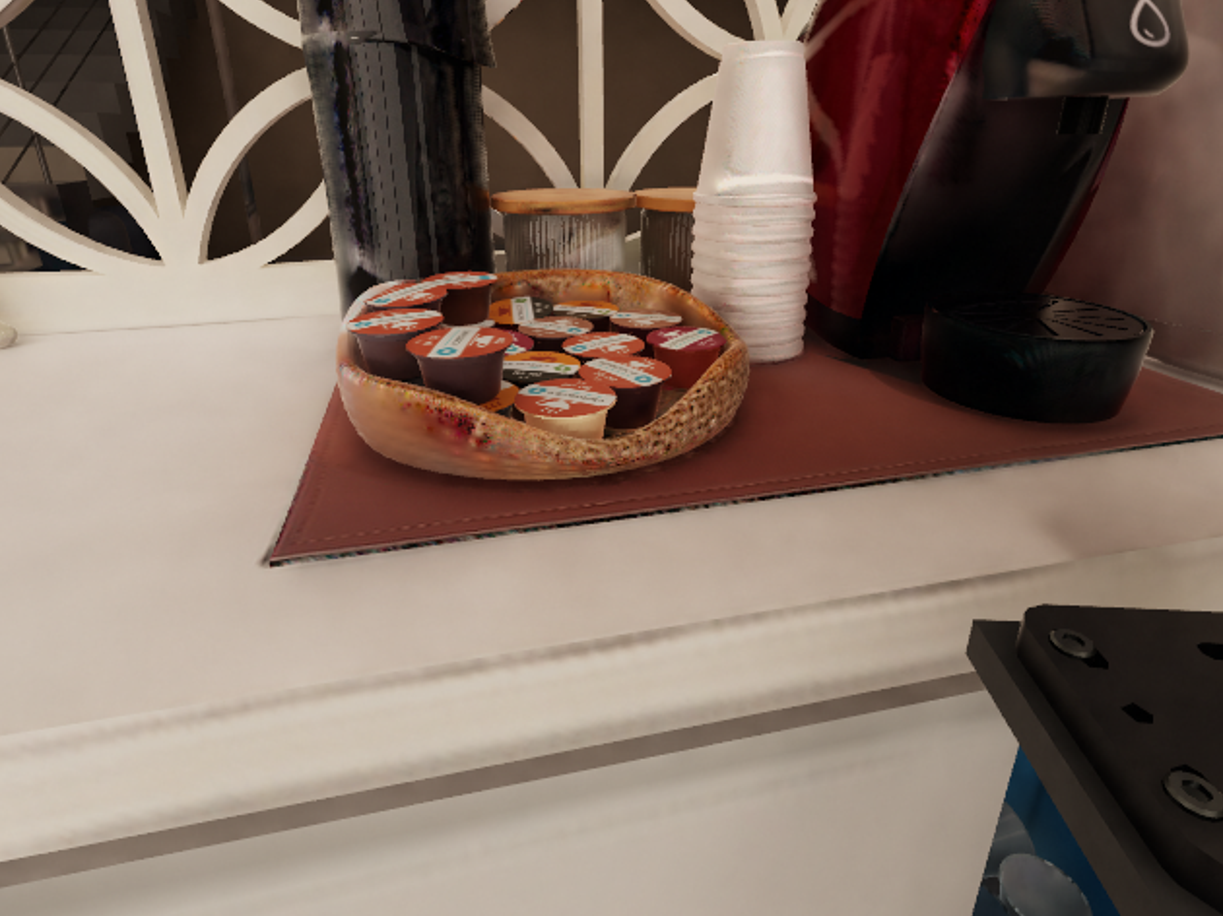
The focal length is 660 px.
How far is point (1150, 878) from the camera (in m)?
0.121
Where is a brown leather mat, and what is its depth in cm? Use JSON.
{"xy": [864, 437], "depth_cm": 32.2}
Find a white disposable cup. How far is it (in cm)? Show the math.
Pixel: (773, 175)
Edge pixels: (755, 40), (755, 207)
Size in the image = 207 - 40 = 167 px
Actual size ≈ 9.1 cm
Distance from the camera = focal length · actual size / size in the image = 660 · 9.1 / 167 = 36.0 cm
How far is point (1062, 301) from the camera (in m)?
0.386
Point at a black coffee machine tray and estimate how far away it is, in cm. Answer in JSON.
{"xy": [1076, 338], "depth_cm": 31.9}
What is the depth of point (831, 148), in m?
0.423
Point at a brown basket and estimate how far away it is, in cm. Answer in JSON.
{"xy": [441, 420], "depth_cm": 26.7}
